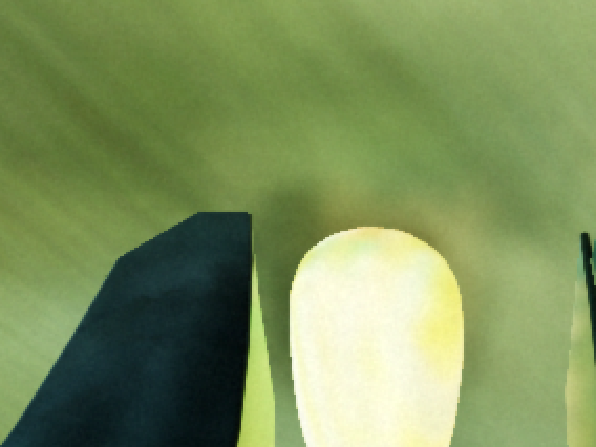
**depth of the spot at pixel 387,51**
I'd estimate 11.3 centimetres.

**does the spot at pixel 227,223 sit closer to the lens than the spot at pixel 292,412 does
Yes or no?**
yes

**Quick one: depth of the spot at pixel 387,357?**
It's roughly 12.1 centimetres from the lens.

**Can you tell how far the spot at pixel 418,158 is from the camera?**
The camera is 12.3 centimetres from the spot at pixel 418,158.

